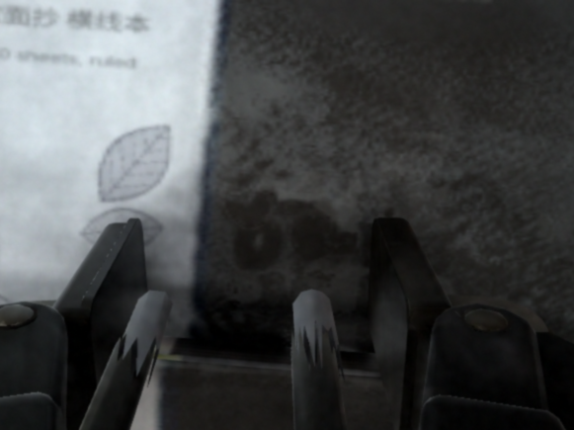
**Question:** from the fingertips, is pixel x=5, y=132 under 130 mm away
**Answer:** yes

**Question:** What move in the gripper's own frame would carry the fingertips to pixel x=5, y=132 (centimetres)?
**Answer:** 4.6 cm to the left, then 2.4 cm up, then 0.6 cm forward

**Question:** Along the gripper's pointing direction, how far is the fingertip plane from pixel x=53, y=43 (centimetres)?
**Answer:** approx. 0.8 cm

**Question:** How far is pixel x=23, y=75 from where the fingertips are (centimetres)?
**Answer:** approx. 5.5 cm

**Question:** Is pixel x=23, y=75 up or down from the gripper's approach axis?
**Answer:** up

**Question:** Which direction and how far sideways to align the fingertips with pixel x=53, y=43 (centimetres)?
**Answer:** 3.6 cm to the left

